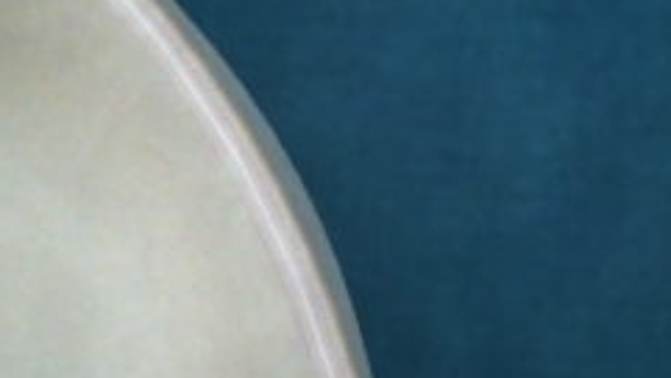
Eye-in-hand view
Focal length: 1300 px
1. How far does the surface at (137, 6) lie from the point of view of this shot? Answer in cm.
Looking through the camera, the surface at (137, 6) is about 7.5 centimetres away.
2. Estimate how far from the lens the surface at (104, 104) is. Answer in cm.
The camera sees the surface at (104, 104) at a depth of 12.6 centimetres.
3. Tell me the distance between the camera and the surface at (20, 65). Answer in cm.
From where the picture was taken, the surface at (20, 65) is about 12.8 centimetres away.
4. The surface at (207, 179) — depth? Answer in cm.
From the lens, the surface at (207, 179) is about 12.0 centimetres away.
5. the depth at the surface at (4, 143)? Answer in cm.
From the viewpoint of this photo, the surface at (4, 143) is 13.3 centimetres away.
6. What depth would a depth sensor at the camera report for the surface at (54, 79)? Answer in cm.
From where the picture was taken, the surface at (54, 79) is about 12.7 centimetres away.
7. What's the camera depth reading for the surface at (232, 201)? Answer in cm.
The range from the camera to the surface at (232, 201) is 11.8 centimetres.
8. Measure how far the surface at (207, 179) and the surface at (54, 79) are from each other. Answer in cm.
In the real scene, the surface at (207, 179) and the surface at (54, 79) are separated by 2.0 centimetres, point to point.
